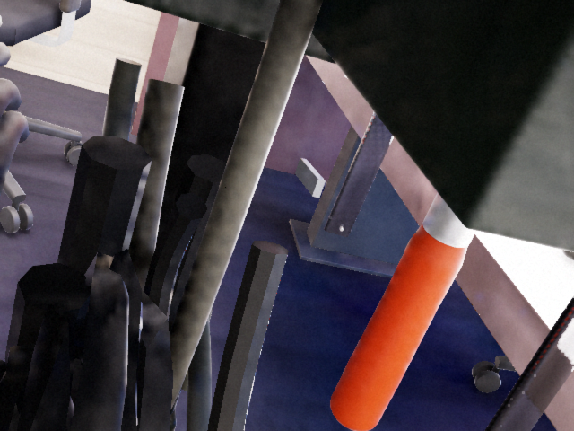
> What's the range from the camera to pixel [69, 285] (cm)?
12.8 centimetres
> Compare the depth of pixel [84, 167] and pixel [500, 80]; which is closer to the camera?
Pixel [500, 80]
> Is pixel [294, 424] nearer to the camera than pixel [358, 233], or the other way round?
Pixel [294, 424]
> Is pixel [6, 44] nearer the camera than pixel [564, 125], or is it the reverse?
Pixel [564, 125]
